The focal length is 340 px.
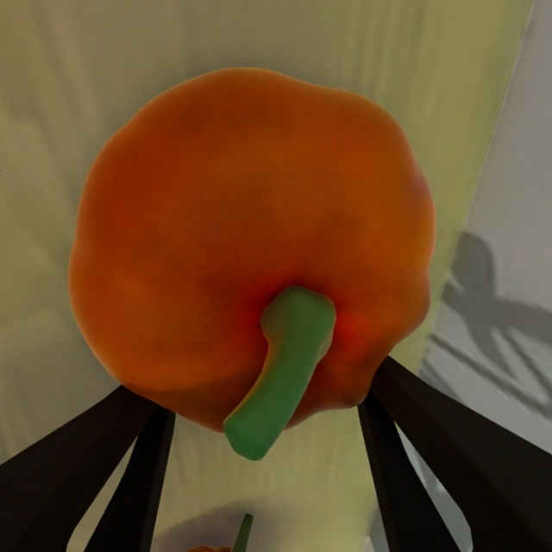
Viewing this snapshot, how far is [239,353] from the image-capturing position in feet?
0.209

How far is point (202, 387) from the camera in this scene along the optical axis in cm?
6.2

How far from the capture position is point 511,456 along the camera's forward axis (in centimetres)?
5.2

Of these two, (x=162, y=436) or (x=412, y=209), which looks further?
(x=162, y=436)

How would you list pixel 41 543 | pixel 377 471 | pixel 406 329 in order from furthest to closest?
1. pixel 377 471
2. pixel 406 329
3. pixel 41 543

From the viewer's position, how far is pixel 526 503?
0.044 metres

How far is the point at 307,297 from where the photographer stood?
6.0cm

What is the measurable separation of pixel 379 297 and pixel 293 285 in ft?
0.055

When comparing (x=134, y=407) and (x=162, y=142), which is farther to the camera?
(x=134, y=407)

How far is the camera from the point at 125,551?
79mm

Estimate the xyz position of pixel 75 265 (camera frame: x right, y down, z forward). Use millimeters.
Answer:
(-37, -2, 63)

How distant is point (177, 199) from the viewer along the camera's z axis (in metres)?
0.050

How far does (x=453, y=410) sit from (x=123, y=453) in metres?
0.067

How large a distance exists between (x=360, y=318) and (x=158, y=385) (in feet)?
0.128

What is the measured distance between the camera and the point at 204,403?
6.5 cm

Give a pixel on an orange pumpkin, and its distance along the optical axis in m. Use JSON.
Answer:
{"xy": [274, 259], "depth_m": 0.056}

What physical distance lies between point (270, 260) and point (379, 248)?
0.062 feet

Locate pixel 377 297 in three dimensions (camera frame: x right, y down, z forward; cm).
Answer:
(1.9, 0.4, 6.4)
